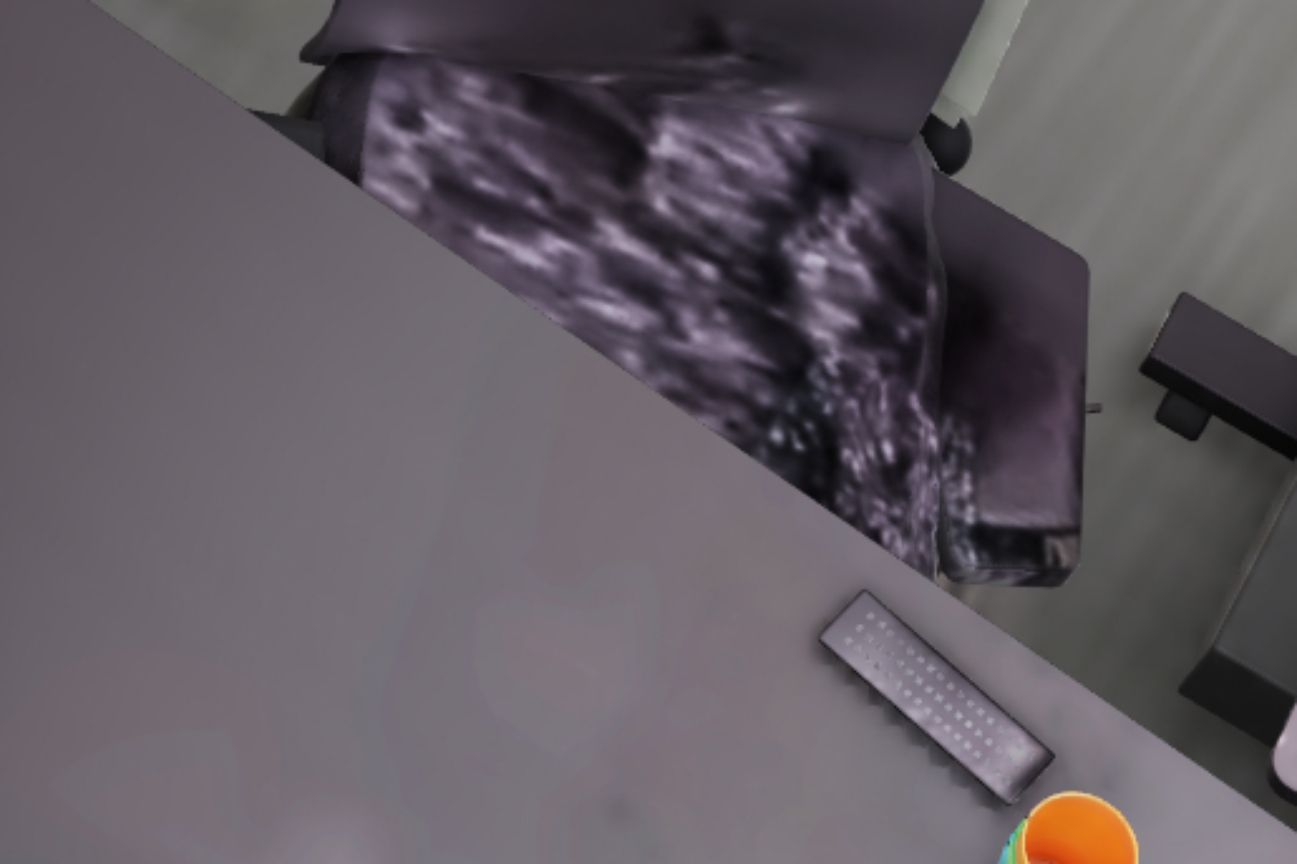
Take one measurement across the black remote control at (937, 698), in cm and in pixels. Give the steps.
True span ≈ 16.7 cm
Opposite edges: (839, 612), (1032, 781)
Span in pixels = √((1032 - 839)² + (781 - 612)²) = 257 px
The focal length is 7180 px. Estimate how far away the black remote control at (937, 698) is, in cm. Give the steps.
Depth = focal length · true span / span in pixels = 7180 · 16.7 / 257 = 466.6 cm
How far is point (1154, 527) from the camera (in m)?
5.664
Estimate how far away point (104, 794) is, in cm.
448.2
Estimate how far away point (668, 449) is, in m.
4.707
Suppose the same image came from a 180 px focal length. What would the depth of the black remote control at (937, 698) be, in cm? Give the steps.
Depth = focal length · true span / span in pixels = 180 · 16.7 / 257 = 11.7 cm
